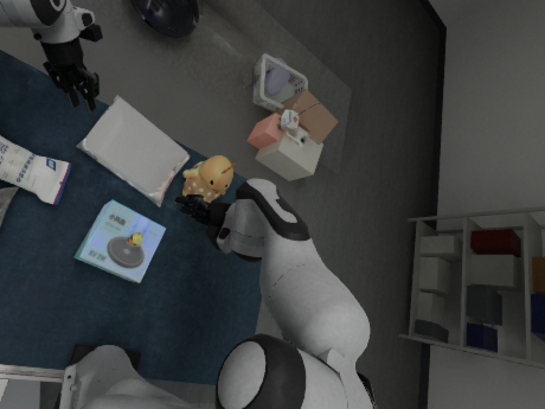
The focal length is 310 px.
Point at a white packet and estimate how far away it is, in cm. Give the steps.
Pixel: (20, 173)
Edge pixels: (9, 182), (24, 148)
Size in pixels = sqrt((24 - 9)^2 + (182 - 148)^2) = 37 px
Real size ≈ 8.7 cm
Distance from the camera = focal length * real size / size in pixels = 310 * 8.7 / 37 = 72.9 cm
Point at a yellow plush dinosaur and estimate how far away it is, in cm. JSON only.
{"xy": [206, 174], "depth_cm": 87.5}
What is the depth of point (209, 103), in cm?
199.9
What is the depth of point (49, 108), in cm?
80.7
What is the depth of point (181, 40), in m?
1.925
